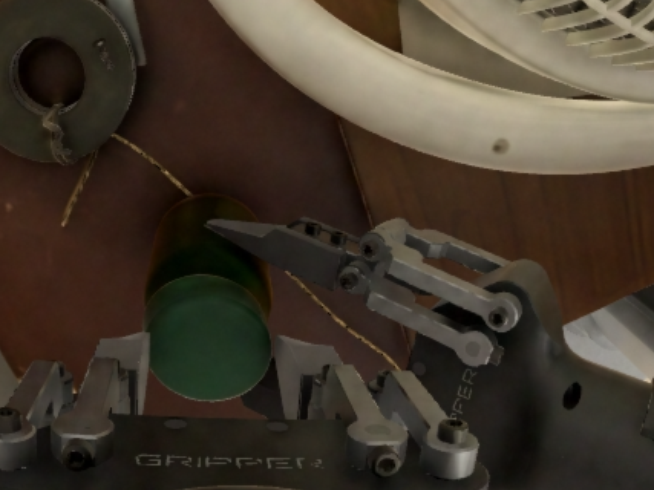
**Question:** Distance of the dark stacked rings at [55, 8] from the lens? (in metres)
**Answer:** 0.244m

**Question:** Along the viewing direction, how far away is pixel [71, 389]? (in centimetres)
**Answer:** 15.4cm

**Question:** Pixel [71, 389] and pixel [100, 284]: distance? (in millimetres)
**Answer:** 160mm

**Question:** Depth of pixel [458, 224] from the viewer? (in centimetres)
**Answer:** 31.5cm

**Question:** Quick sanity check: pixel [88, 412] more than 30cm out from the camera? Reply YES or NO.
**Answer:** NO

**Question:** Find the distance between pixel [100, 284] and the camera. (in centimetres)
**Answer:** 30.8cm

